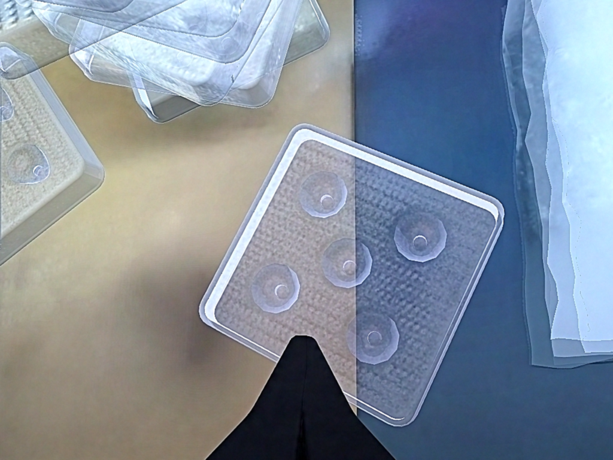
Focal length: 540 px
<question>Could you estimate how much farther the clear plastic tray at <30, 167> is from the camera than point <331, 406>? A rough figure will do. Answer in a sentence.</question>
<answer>Along the optical axis, the clear plastic tray at <30, 167> is offset behind point <331, 406> by 0.19 metres.</answer>
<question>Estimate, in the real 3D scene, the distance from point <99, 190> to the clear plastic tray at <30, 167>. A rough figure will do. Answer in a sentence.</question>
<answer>A string stretched from point <99, 190> to the clear plastic tray at <30, 167> would measure 0.03 metres.</answer>
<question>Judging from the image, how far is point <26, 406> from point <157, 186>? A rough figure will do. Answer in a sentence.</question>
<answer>The distance from point <26, 406> to point <157, 186> is 0.12 metres.</answer>
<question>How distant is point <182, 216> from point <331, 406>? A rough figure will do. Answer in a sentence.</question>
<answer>Going straight from point <331, 406> to point <182, 216> covers 0.20 metres.</answer>
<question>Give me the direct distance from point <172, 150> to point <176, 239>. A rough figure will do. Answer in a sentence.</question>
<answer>Measured point to point, point <172, 150> and point <176, 239> are 0.05 metres apart.</answer>
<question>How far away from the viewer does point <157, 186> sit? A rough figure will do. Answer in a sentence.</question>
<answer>Looking through the camera, point <157, 186> is about 0.27 metres away.</answer>
